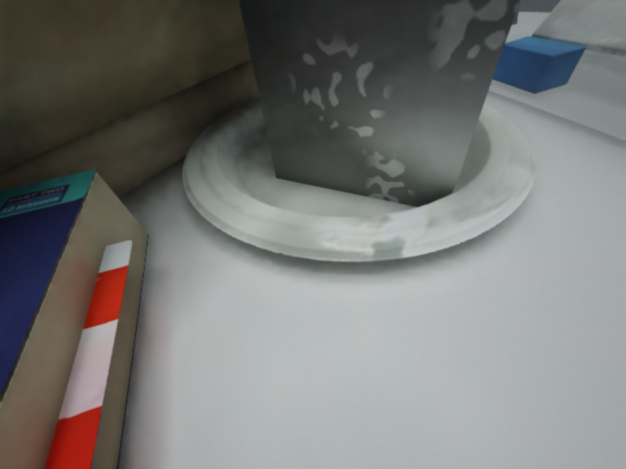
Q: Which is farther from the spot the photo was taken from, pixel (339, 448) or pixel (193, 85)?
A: Pixel (193, 85).
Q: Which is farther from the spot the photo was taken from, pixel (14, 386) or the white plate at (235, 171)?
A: The white plate at (235, 171).
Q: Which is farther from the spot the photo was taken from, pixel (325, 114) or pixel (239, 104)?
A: Pixel (239, 104).
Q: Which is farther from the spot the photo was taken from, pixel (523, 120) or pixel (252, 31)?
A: Pixel (523, 120).
